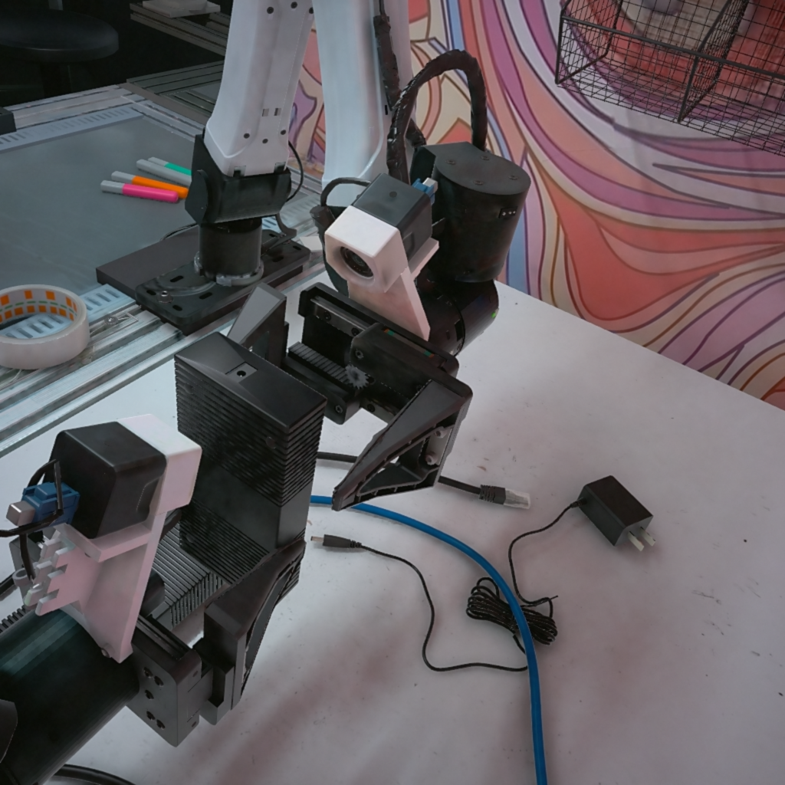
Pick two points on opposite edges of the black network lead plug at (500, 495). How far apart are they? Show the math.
True size ≈ 4.2 cm
Endpoints: (480, 491), (530, 501)
Apparent size = sqrt((530 - 480)^2 + (501 - 491)^2) = 51 px
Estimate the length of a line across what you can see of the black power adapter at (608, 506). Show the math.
True size ≈ 6.9 cm
Endpoints: (585, 485), (651, 545)
Apparent size = sqrt((651 - 585)^2 + (545 - 485)^2) = 89 px
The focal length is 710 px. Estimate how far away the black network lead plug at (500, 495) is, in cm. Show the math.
Depth = focal length * true size / apparent size = 710 * 4.2 / 51 = 58.5 cm
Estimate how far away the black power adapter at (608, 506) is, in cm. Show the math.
Depth = focal length * true size / apparent size = 710 * 6.9 / 89 = 55.0 cm
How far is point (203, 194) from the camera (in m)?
0.650
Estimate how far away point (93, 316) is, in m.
0.686
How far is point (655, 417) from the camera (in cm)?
70.9
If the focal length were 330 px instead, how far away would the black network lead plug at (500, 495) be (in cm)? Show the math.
Depth = focal length * true size / apparent size = 330 * 4.2 / 51 = 27.2 cm
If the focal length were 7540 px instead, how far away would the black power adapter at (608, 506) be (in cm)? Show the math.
Depth = focal length * true size / apparent size = 7540 * 6.9 / 89 = 584.6 cm
